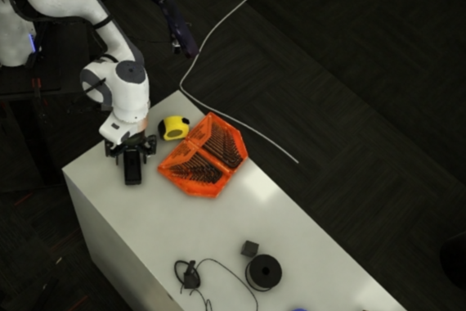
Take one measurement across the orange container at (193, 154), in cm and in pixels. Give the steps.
True size ≈ 18.4 cm
Edge pixels: (184, 139), (231, 176)
Apparent size = √((231 - 184)² + (176 - 139)²) = 60 px
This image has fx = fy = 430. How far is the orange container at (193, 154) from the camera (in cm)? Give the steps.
Distance = focal length · true size / apparent size = 430 · 18.4 / 60 = 131.9 cm
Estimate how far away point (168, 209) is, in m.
1.214
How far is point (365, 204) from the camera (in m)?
2.525
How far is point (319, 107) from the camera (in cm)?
282.4
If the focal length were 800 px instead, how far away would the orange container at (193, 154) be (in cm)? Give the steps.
Distance = focal length · true size / apparent size = 800 · 18.4 / 60 = 245.3 cm
